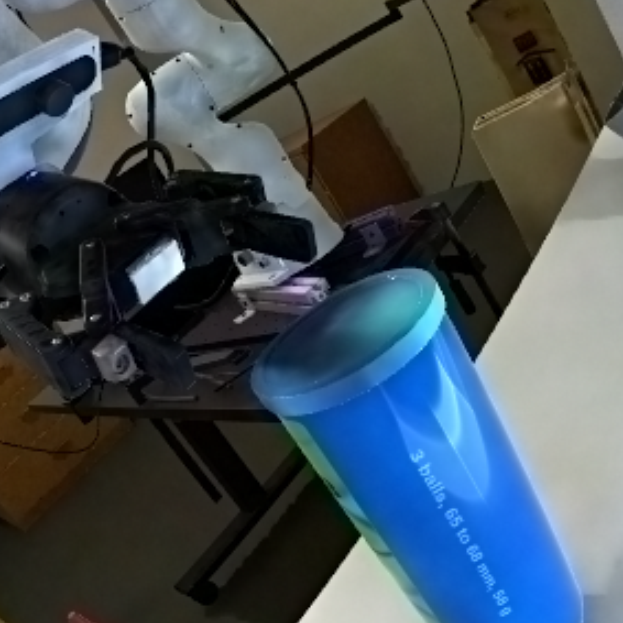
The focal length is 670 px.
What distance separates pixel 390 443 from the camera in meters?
0.22

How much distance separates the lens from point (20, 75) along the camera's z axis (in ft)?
1.01

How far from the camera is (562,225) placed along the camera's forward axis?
0.73m

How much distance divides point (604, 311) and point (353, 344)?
38.9 cm

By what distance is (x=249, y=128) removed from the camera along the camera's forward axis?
39.21 inches

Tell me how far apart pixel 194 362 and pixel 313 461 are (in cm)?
89.5

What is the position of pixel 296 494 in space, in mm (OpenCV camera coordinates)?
(-43, 569, 2026)

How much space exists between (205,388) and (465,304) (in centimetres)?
47.5

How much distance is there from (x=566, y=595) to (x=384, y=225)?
0.86 m

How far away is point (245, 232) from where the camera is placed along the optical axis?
0.33 m

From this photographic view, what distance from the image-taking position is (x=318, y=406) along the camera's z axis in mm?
219

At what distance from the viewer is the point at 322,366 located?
0.758 feet

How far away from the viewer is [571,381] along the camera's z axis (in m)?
0.49

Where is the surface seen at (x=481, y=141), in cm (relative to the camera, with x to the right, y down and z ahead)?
(35.3, -34.6, 131.6)

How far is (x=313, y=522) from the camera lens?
6.064 feet

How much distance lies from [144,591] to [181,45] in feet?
5.59

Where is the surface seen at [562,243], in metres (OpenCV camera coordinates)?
(0.274, -0.073, 0.691)

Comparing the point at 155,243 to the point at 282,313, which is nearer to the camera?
the point at 155,243

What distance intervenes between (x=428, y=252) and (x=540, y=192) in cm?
44.7
